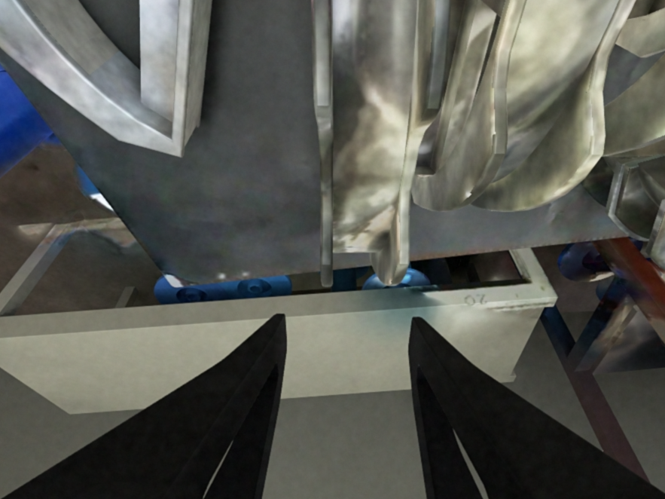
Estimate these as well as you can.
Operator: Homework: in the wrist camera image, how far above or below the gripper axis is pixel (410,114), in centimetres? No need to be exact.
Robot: 6 cm up
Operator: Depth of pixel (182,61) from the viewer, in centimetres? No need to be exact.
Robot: 13 cm
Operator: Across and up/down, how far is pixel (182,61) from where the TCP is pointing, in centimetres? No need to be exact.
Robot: 6 cm to the left / 8 cm up
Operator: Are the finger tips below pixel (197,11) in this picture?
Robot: yes
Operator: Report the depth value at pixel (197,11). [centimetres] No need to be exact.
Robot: 12 cm
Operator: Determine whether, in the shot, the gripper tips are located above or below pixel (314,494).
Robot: above
